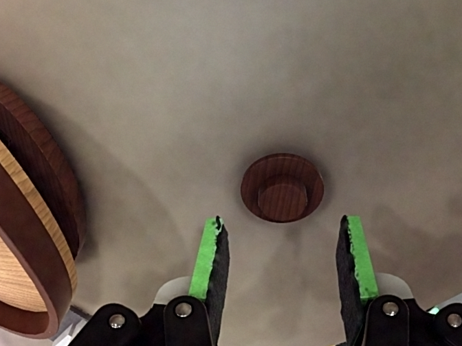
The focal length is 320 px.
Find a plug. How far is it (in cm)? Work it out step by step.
Position in the image: (298, 187)
Edges: (240, 188), (323, 188)
Size in pixels = 323 - 240 = 83 px
True size ≈ 3.9 cm
Depth = focal length · true size / size in pixels = 320 · 3.9 / 83 = 15.0 cm
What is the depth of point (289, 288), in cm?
20.4
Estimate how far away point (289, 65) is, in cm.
13.4
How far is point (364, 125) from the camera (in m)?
0.147
